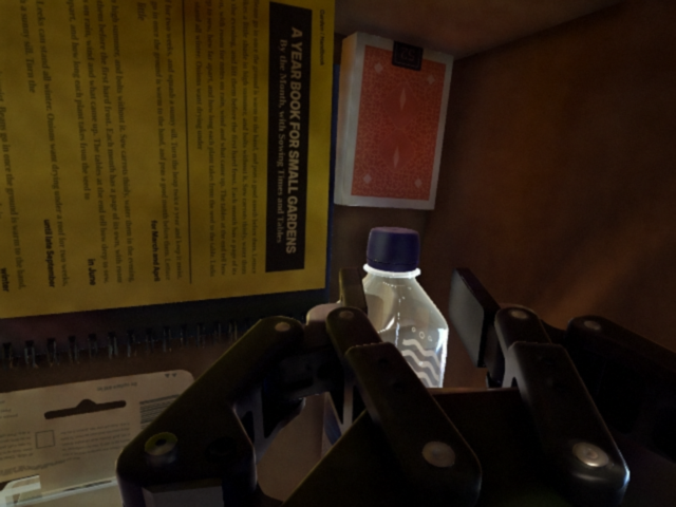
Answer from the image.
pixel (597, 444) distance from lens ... 2.9 inches.
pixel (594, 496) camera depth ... 2.6 inches.
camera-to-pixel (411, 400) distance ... 3.3 inches.
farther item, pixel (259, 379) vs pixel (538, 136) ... Pixel (538, 136).
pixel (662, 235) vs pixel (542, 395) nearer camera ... Pixel (542, 395).
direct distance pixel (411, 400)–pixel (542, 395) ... 1.0 inches.
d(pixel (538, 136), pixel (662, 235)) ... 3.0 inches.
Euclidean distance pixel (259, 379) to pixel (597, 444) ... 2.7 inches.
